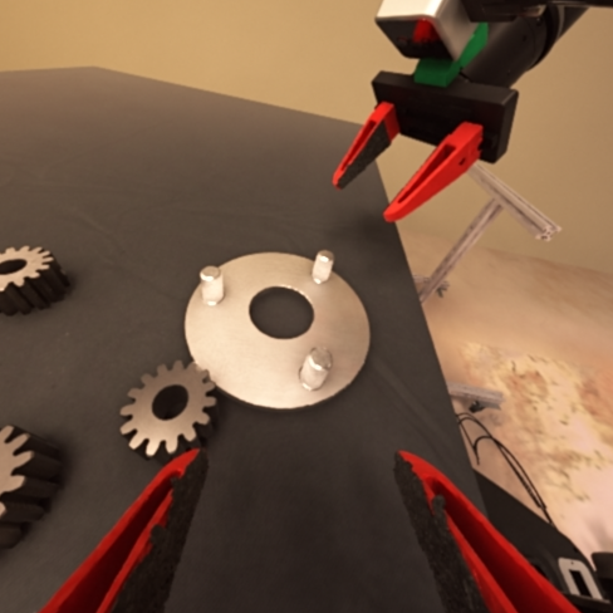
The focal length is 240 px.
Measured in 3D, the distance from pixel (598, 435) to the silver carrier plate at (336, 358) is 180.9 cm.
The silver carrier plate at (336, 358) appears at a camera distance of 17.3 cm.
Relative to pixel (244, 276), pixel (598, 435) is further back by 110.1 cm.
